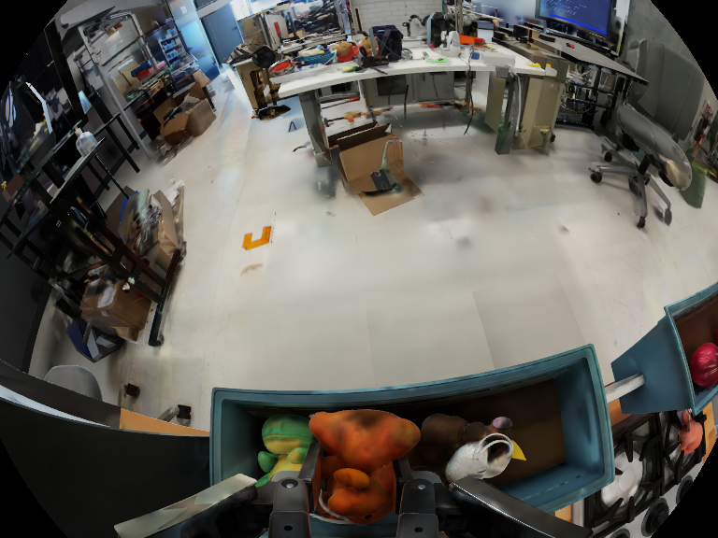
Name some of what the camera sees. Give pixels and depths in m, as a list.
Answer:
- orange brown plush toy (360,479): 0.094 m

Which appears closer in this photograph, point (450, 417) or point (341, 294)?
point (450, 417)

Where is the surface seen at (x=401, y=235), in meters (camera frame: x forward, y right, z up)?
(1.142, 0.180, 0.141)

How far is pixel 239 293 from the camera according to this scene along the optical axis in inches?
43.85

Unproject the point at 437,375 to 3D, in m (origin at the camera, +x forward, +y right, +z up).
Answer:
(0.814, 0.252, -0.346)

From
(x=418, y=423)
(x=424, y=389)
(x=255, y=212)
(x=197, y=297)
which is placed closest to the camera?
(x=424, y=389)

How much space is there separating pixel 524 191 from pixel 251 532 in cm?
151.7

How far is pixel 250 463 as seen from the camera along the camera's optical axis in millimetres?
158

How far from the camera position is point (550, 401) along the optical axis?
0.510ft

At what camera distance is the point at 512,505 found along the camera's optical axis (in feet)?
0.182

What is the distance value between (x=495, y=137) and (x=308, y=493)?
74.56 inches

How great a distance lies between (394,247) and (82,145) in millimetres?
1378

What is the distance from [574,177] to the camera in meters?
1.193

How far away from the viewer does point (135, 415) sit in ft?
1.008

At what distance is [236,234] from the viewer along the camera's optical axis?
1321 millimetres

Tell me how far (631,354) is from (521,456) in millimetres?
201

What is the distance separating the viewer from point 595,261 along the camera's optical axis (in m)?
0.907

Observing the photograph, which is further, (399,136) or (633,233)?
(399,136)
